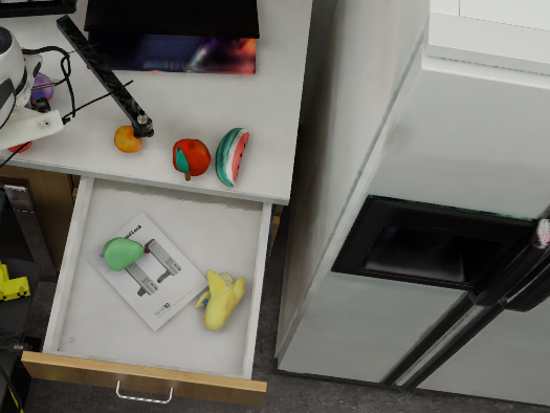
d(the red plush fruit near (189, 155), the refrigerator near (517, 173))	0.7 m
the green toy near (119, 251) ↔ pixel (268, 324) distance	0.9 m
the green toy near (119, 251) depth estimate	1.9 m
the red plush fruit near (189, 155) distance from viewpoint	1.8 m
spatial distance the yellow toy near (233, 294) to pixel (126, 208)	0.3 m
